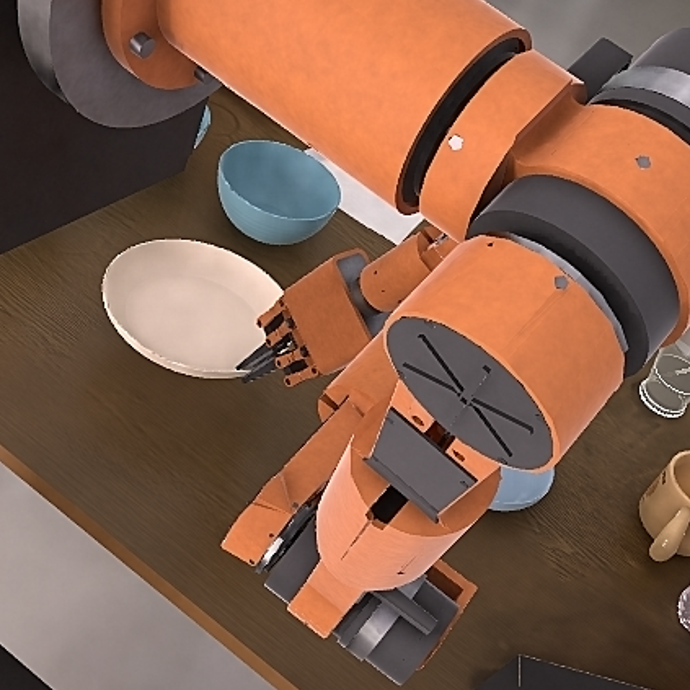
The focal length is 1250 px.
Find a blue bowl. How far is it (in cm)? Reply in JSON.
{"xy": [299, 201], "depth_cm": 149.3}
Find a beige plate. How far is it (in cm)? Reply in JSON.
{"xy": [172, 323], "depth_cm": 122.0}
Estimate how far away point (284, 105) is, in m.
0.45
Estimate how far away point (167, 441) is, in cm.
118.2
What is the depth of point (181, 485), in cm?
115.3
